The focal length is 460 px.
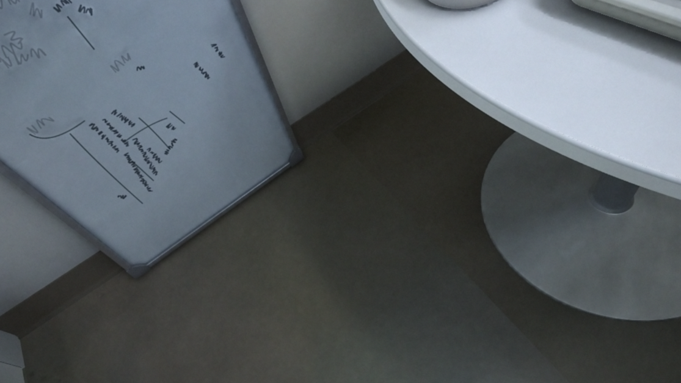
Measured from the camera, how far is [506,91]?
0.368m

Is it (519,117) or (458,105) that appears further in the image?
(458,105)

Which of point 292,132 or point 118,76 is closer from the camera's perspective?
point 118,76

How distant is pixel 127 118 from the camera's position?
945 mm

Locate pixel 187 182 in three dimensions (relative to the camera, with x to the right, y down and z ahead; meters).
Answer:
(-0.388, -0.023, 1.143)

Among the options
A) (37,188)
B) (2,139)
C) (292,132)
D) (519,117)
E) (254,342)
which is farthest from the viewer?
(292,132)

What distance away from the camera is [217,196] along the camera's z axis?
1237 mm

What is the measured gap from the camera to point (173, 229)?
1.215 meters

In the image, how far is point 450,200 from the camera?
1.157 m

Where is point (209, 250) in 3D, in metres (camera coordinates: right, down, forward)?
(-0.357, 0.161, 1.231)

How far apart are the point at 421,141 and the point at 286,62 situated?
1.409ft

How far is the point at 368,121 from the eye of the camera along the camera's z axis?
1355 mm

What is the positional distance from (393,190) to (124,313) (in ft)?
2.549

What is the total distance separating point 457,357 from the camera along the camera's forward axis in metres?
0.957

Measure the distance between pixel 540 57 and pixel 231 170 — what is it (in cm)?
94.7

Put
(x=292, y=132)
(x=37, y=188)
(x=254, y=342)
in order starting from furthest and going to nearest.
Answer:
(x=292, y=132) → (x=254, y=342) → (x=37, y=188)

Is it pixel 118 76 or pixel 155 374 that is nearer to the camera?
pixel 118 76

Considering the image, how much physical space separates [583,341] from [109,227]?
107.8 cm

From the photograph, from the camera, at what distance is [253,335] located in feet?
3.530

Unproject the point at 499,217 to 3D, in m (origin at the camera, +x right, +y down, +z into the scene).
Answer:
(0.377, 0.062, 1.093)

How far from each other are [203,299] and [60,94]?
1.906 ft

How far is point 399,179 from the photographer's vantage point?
122.4 cm

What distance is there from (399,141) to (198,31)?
61.4 centimetres
